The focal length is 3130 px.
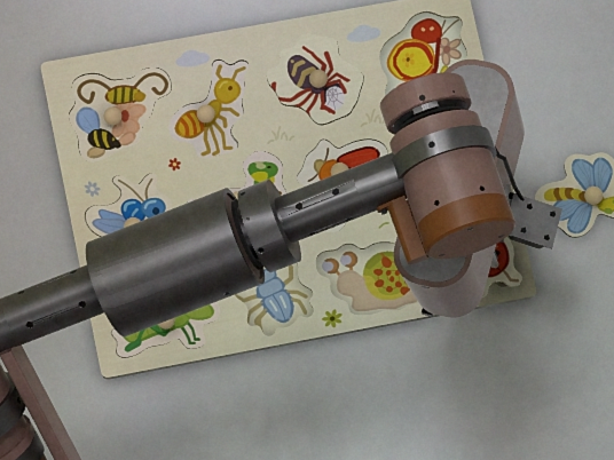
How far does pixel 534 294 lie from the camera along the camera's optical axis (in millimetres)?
2107

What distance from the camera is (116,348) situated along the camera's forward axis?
2.097 meters

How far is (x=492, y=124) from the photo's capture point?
1927mm

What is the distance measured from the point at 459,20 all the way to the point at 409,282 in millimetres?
305

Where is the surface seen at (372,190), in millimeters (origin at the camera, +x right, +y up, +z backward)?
(38, 23, -1780)

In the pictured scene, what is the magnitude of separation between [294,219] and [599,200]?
1.270 ft

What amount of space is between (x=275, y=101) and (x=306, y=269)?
0.120m

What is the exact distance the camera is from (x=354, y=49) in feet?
7.045

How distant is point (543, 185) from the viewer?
2.128 metres

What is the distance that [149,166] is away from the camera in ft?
6.979

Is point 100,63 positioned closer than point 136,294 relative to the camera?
No

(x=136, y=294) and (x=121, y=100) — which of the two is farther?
(x=121, y=100)

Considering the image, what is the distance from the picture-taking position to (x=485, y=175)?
69.30 inches

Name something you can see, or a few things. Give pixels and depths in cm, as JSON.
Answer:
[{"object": "wooden insect puzzle board", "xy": [395, 46], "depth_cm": 215.2}]

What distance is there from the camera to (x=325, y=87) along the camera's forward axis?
214.1 cm

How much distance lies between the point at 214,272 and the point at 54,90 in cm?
39.3

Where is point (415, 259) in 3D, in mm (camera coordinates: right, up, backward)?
(61, -17, -1773)

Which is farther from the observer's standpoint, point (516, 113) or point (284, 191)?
point (284, 191)
